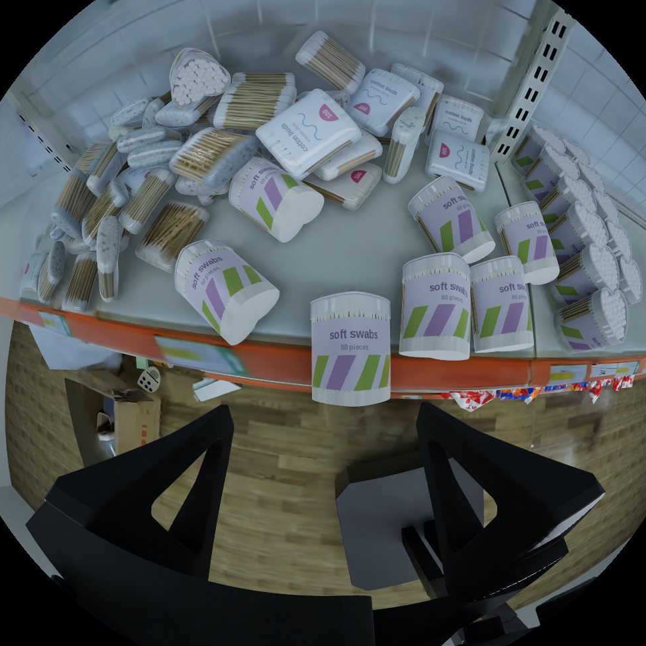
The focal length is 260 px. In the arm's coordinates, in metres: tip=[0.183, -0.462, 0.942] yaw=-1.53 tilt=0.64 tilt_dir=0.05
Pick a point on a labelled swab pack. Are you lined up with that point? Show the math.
Labelled swab pack: pixel (327, 135)
Where the gripper would land if lowered vertically: (329, 385)
Offset right in the picture ≈ 0.005 m
Offset up in the picture ≈ 0.208 m
Picture right, in the arm's axes = (cos(yaw), sin(yaw)) = (cos(-1.53), sin(-1.53)) = (0.041, -0.999)
Picture up, in the arm's axes = (-sin(yaw), cos(yaw)) = (0.999, 0.041)
Move = offset right × picture right + offset up × picture up = 0.005 × (0.041, -0.999) + 0.208 × (0.999, 0.041) = (0.208, 0.004) m
Target = tip + move = (0.183, -0.462) + (0.208, 0.004) = (0.391, -0.458) m
Distance to move = √(0.208² + 0.004²) = 0.208 m
Lined up (within 0.02 m)? 0.208 ≥ 0.02, so no
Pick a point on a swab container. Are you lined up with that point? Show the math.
Swab container: pixel (441, 217)
Where the gripper would land if lowered vertically: (329, 385)
Offset right in the picture ≈ 0.105 m
Offset up in the picture ≈ 0.149 m
Picture right, in the arm's axes = (cos(yaw), sin(yaw)) = (cos(-1.53), sin(-1.53)) = (0.041, -0.999)
Picture up, in the arm's axes = (-sin(yaw), cos(yaw)) = (0.999, 0.041)
Move = offset right × picture right + offset up × picture up = 0.105 × (0.041, -0.999) + 0.149 × (0.999, 0.041) = (0.153, -0.099) m
Target = tip + move = (0.183, -0.462) + (0.153, -0.099) = (0.336, -0.561) m
Distance to move = √(0.153² + (-0.099)²) = 0.182 m
Lined up (within 0.02 m)? 0.182 ≥ 0.02, so no
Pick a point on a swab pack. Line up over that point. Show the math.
Swab pack: pixel (134, 112)
Where the gripper would land if lowered vertically: (329, 385)
Offset right in the picture ≈ -0.229 m
Offset up in the picture ≈ 0.307 m
Picture right, in the arm's axes = (cos(yaw), sin(yaw)) = (cos(-1.53), sin(-1.53)) = (0.041, -0.999)
Picture up, in the arm's axes = (-sin(yaw), cos(yaw)) = (0.999, 0.041)
Move = offset right × picture right + offset up × picture up = -0.229 × (0.041, -0.999) + 0.307 × (0.999, 0.041) = (0.297, 0.241) m
Target = tip + move = (0.183, -0.462) + (0.297, 0.241) = (0.480, -0.221) m
Distance to move = √(0.297² + 0.241²) = 0.382 m
Lined up to begin with (within 0.02 m)? 0.382 ≥ 0.02, so no
